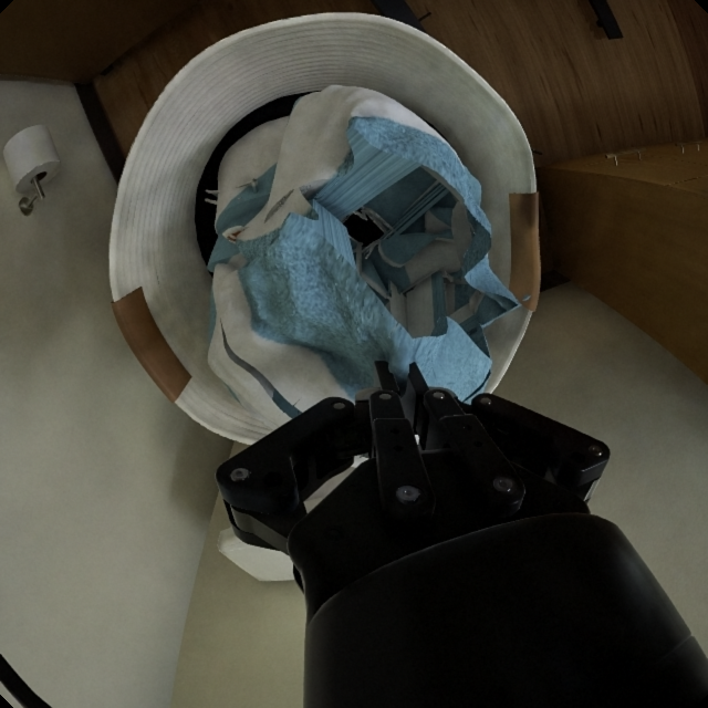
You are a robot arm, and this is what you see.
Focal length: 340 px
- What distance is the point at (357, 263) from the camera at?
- It's roughly 37.2 cm from the lens.
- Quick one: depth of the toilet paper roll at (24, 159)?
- Looks like 35.4 cm.
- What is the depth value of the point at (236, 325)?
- Approximately 20.0 cm.
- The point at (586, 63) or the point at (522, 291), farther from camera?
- The farther one is the point at (586, 63).
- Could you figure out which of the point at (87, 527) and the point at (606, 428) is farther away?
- Looks like the point at (606, 428).
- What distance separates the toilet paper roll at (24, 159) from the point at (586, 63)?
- I'd say 159.7 cm.
